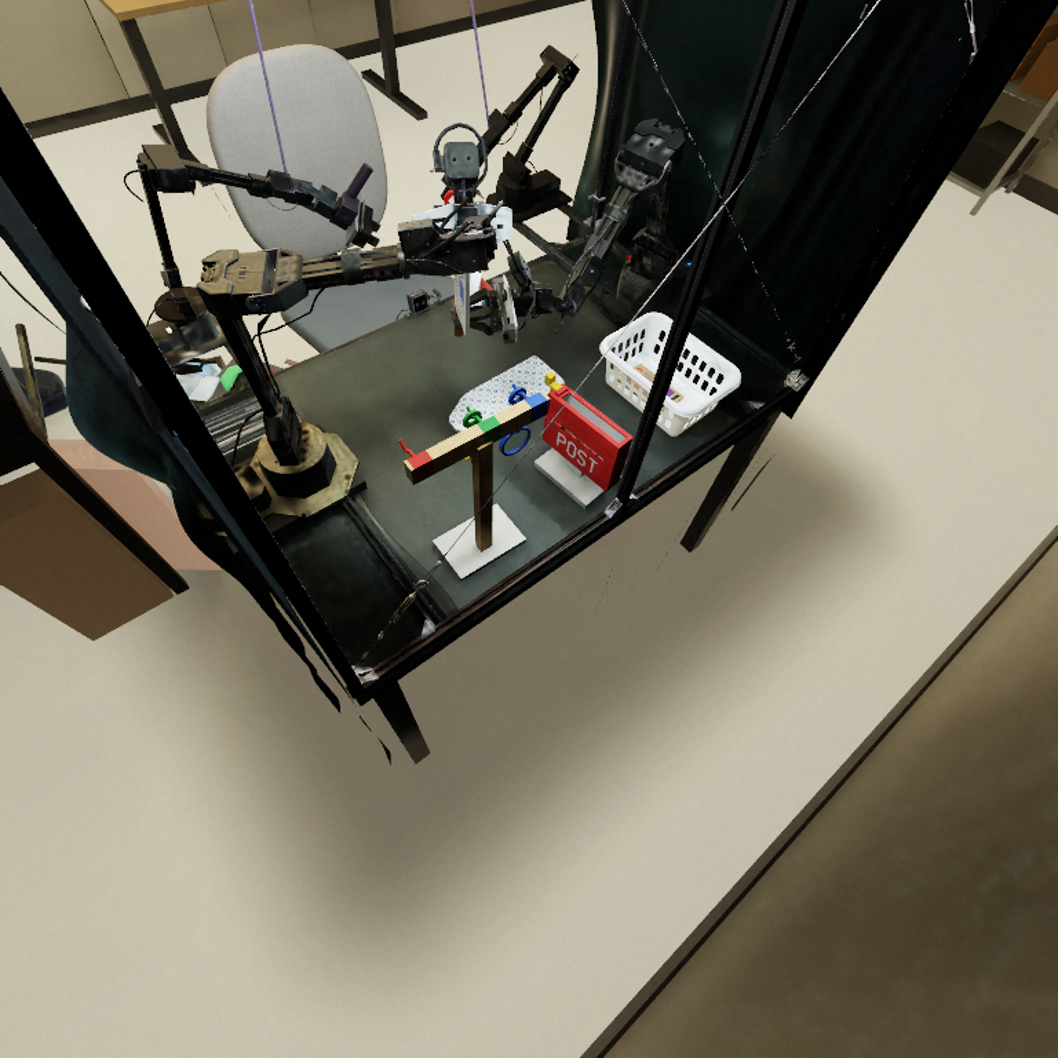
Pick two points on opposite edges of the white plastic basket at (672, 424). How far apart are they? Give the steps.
Actual span ~ 20.1 cm
Opposite edges: (663, 429), (718, 354)
Span in the image = sqrt((718 - 663)**2 + (429 - 354)**2) = 93 px
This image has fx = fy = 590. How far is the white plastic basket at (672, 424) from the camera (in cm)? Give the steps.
Distance = focal length * actual span / span in the image = 590 * 20.1 / 93 = 127.5 cm
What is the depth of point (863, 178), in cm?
107.9
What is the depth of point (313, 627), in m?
0.726
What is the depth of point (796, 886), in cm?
123.9
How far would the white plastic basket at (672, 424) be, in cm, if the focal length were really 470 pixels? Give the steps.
Distance = focal length * actual span / span in the image = 470 * 20.1 / 93 = 101.6 cm
